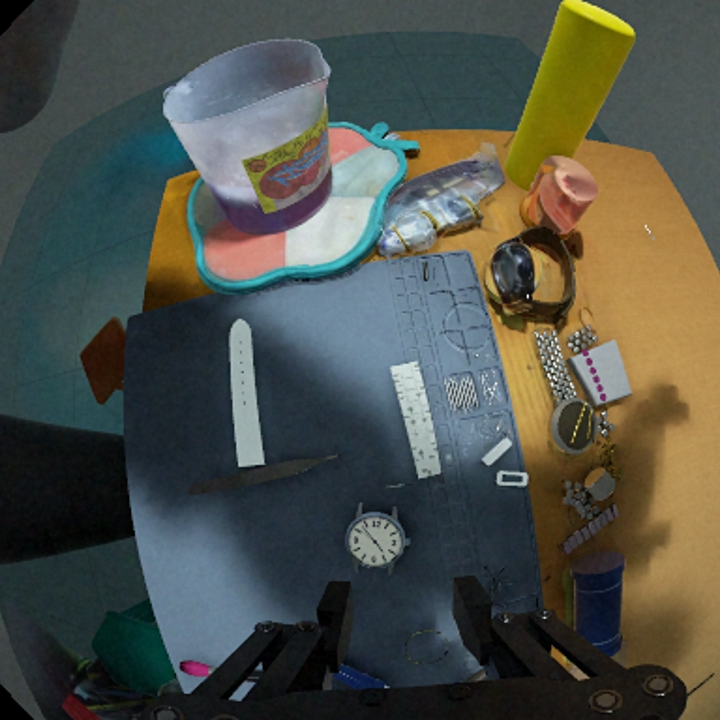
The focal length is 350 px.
**Question:** wrist view, how much up or down to line the jaws with the translucent plastic jug (centimeters)?
**Answer:** 21.5 centimeters up in the tool frame.

**Question:** Give the straight-line distance between the spot at (512, 570) and the tool tip. Answer in centimeters.
**Answer:** Around 13.6 centimeters, I'd say.

**Question:** With respect to the gripper, is the translucent plastic jug located on the left or on the right?
**Answer:** Left, judging by the image.

**Question:** What's the sideways correction so the jaws line up with the spot at (169, 195) (centimeters)?
**Answer:** Just about 21.8 centimeters left.

**Question:** so is the spot at (482, 259) left of the tool tip or what
Yes or no?
**Answer:** No

